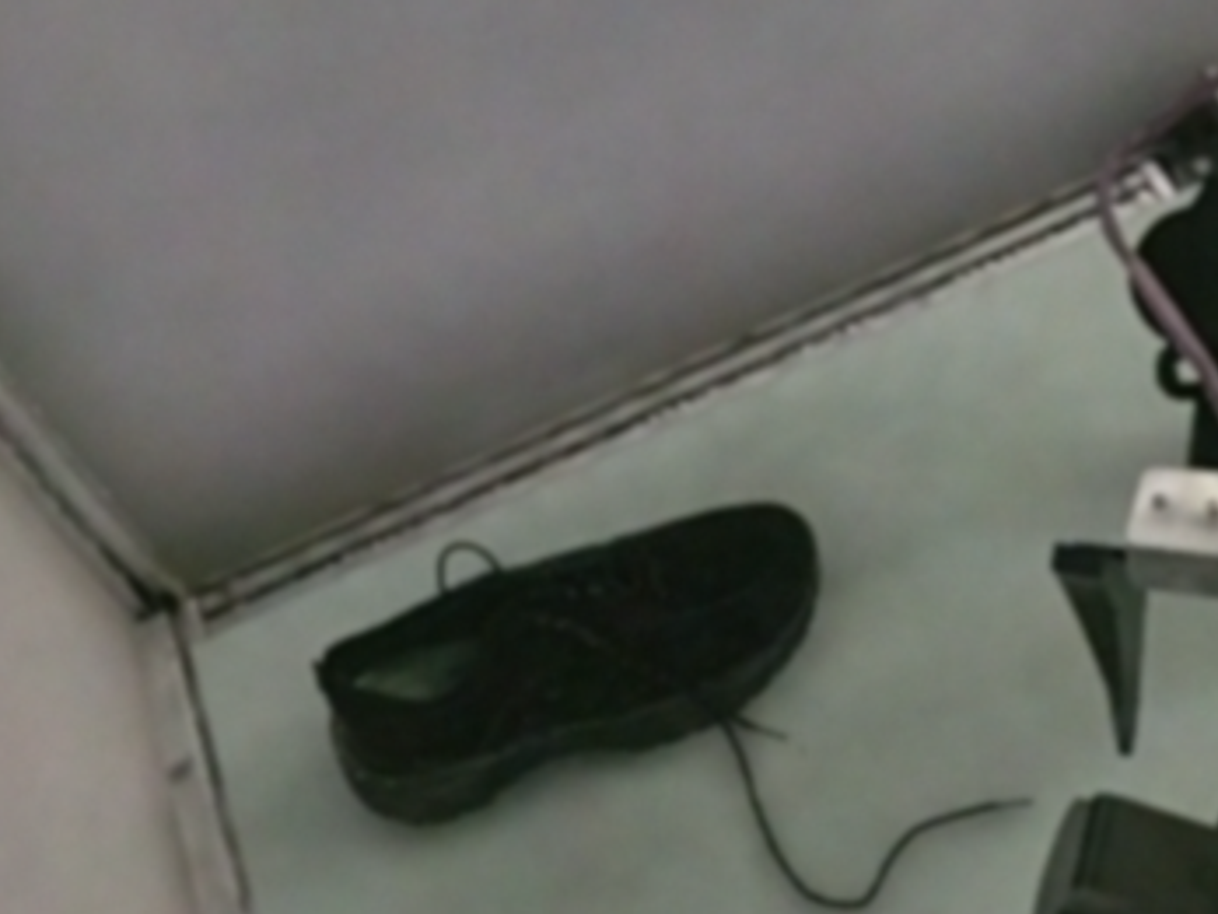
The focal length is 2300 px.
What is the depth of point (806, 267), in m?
1.445
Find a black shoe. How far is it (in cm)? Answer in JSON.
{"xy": [481, 716], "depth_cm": 119.8}
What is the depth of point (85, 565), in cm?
134.1
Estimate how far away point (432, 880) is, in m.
1.229
